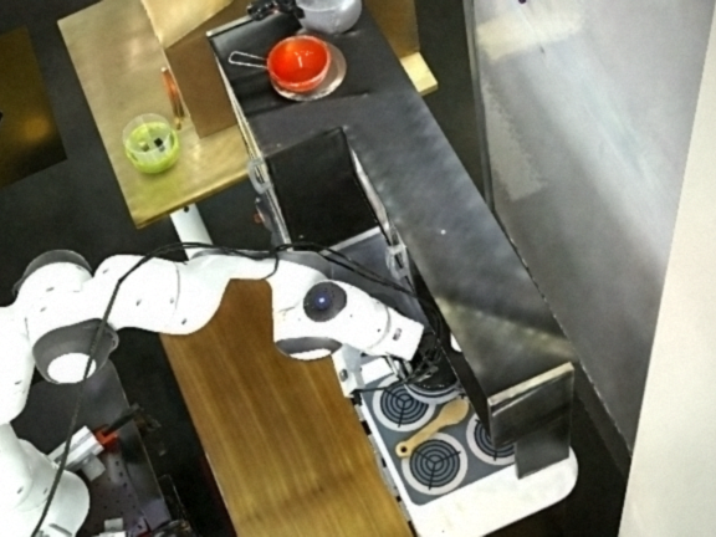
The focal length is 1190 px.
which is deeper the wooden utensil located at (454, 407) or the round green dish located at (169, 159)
round green dish
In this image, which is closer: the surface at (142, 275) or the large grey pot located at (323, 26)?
surface at (142, 275)
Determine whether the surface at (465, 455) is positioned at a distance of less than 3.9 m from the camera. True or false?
True.
